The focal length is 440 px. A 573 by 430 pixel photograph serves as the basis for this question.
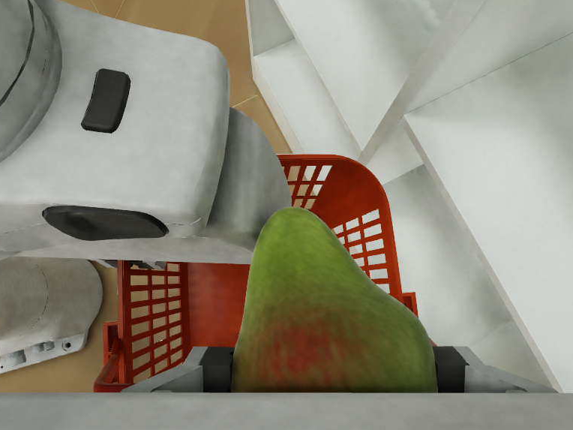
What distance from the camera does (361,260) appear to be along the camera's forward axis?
655mm

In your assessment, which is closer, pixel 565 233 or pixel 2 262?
pixel 565 233

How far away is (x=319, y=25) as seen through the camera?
1.476ft

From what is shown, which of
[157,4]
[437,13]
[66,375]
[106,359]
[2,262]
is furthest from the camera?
[157,4]

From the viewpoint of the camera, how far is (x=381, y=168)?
1.650 ft

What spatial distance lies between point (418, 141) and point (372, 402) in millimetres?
246

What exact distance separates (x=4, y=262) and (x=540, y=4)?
0.57 metres

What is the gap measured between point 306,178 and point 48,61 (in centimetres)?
64.7

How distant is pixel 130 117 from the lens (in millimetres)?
128

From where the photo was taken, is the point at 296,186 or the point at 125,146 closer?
the point at 125,146

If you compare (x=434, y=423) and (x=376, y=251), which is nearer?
(x=434, y=423)

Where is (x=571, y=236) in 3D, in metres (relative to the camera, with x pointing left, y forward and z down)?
(-0.199, 0.297, 0.015)

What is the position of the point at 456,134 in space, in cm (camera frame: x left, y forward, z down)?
(-12.2, 30.8, -5.7)

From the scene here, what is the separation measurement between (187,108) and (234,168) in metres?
0.03

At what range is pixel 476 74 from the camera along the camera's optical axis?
30.5 centimetres

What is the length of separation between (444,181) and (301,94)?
43.3 cm

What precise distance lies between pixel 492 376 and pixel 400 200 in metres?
0.56

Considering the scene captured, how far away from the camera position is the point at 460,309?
0.64m

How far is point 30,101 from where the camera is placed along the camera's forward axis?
119 mm

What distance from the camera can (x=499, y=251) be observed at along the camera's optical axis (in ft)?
0.96

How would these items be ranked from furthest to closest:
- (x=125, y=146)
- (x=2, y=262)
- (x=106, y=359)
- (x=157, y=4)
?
(x=157, y=4)
(x=2, y=262)
(x=106, y=359)
(x=125, y=146)

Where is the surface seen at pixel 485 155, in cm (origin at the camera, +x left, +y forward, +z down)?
(-14.2, 30.6, -4.2)

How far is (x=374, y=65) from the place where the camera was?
444mm
